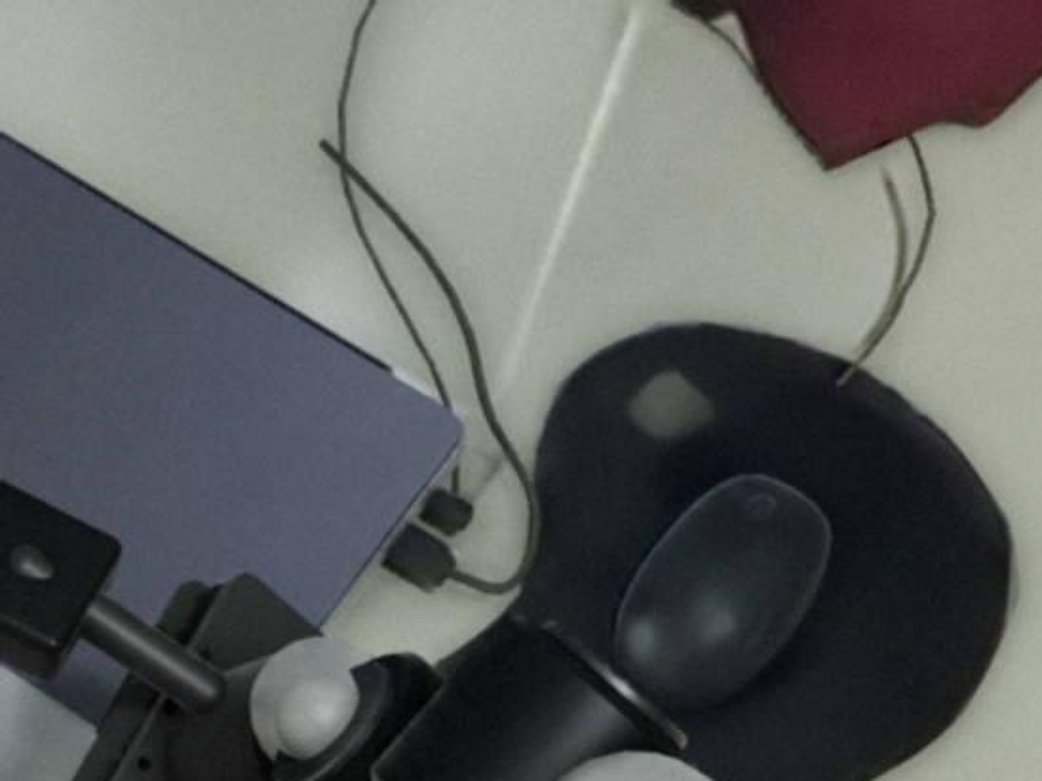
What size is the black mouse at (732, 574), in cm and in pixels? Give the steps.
Physical span ≈ 8.8 cm
Edges: (656, 689), (790, 488)
Span in pixels = sqrt((790 - 656)^2 + (689 - 488)^2) = 242 px
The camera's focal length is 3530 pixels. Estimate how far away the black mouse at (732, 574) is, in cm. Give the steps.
Depth = focal length * physical span / span in pixels = 3530 * 8.8 / 242 = 128.4 cm
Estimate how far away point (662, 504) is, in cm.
126.1
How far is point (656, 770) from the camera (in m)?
0.830
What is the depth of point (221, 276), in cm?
127.0
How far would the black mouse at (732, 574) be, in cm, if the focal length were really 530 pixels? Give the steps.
Depth = focal length * physical span / span in pixels = 530 * 8.8 / 242 = 19.3 cm
